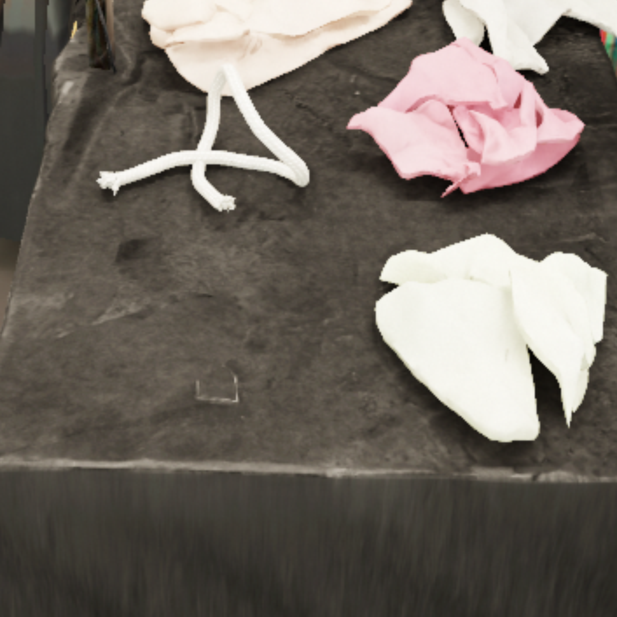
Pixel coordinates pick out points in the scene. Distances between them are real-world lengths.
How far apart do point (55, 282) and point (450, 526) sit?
40.0 cm

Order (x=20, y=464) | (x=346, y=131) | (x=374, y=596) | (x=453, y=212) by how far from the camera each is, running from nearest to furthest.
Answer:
(x=20, y=464) < (x=374, y=596) < (x=453, y=212) < (x=346, y=131)

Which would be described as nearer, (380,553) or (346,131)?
(380,553)

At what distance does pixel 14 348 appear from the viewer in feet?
3.681

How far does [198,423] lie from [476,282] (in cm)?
26.4

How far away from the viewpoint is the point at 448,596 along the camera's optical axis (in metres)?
1.101

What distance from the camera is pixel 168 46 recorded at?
144.5 centimetres

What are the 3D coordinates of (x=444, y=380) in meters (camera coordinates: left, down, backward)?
(-0.105, 0.055, -1.071)

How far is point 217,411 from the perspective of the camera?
1.074 metres

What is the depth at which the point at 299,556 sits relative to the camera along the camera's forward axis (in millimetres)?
1074

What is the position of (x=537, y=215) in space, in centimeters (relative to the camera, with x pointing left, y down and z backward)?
(-21.5, -8.7, -130.5)

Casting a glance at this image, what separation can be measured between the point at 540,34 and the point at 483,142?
28.6cm

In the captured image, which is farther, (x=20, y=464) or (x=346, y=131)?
(x=346, y=131)

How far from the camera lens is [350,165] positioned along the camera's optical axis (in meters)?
1.354

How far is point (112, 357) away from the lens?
1.118 meters

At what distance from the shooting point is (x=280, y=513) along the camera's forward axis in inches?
41.34

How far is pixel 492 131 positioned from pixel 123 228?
35.7 cm
